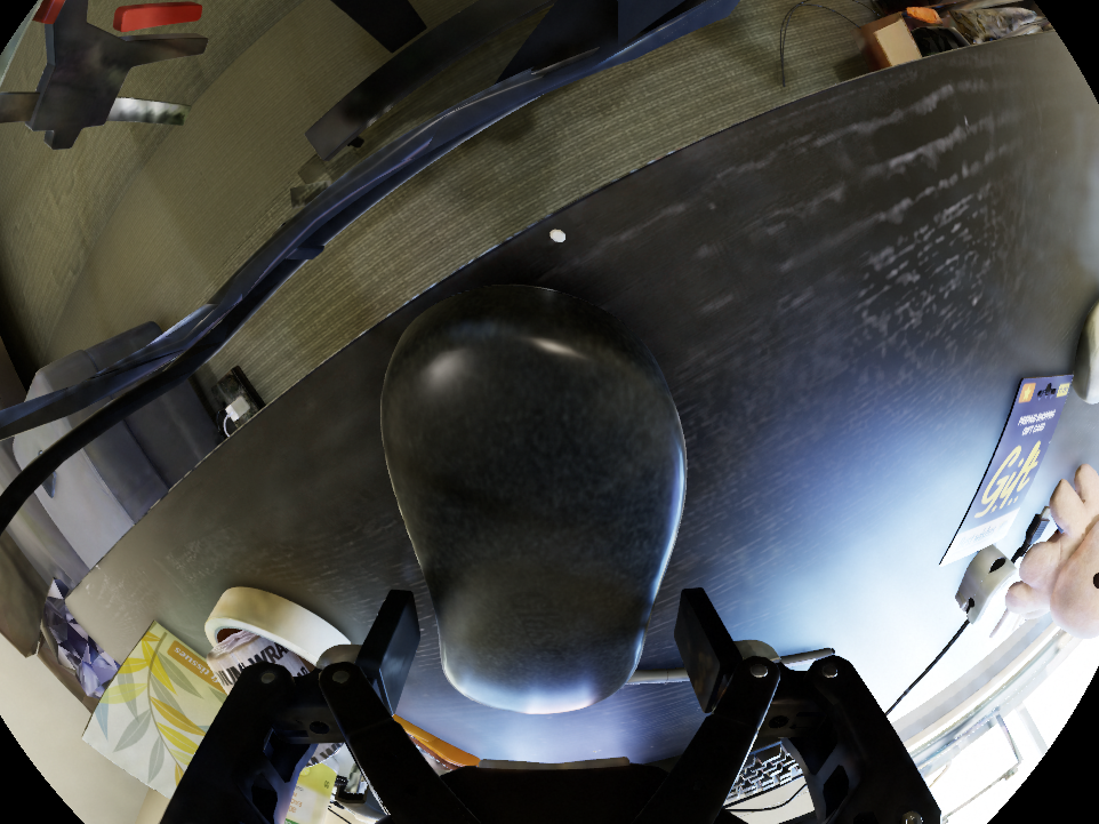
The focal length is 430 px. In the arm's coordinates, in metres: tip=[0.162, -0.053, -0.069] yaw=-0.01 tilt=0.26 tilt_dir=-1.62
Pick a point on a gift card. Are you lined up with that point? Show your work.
Gift card: at (997, 479)
Where the gripper would land: (545, 556)
Offset right in the picture ≈ 0.275 m
Offset up in the picture ≈ 0.009 m
Picture right, in the arm's axes = (cos(yaw), sin(yaw)) = (cos(-0.01), sin(-0.01)) = (1.000, -0.010)
Picture up, in the arm's axes = (-sin(yaw), cos(yaw)) = (0.010, 1.000)
Move = offset right · picture right + offset up · picture up = 0.275 · (1.000, -0.010) + 0.009 · (0.010, 1.000) = (0.275, 0.006) m
Goal = tip + move = (0.162, -0.053) + (0.275, 0.006) = (0.437, -0.047) m
Length of the move = √(0.275² + 0.006²) = 0.275 m
Lined up (within 0.02 m)? 0.275 ≥ 0.02, so no
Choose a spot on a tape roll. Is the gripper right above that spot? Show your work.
Tape roll: at (241, 608)
Where the gripper would land: (545, 556)
Offset right in the picture ≈ -0.153 m
Offset up in the picture ≈ -0.048 m
Picture right, in the arm's axes = (cos(yaw), sin(yaw)) = (cos(-0.01), sin(-0.01)) = (1.000, -0.010)
Picture up, in the arm's axes = (-sin(yaw), cos(yaw)) = (0.010, 1.000)
Move = offset right · picture right + offset up · picture up = -0.153 · (1.000, -0.010) + (-0.048) · (0.010, 1.000) = (-0.153, -0.046) m
Goal = tip + move = (0.162, -0.053) + (-0.153, -0.046) = (0.009, -0.099) m
Length of the move = √((-0.153)² + (-0.046)²) = 0.160 m
Lined up (within 0.02 m)? 0.160 ≥ 0.02, so no
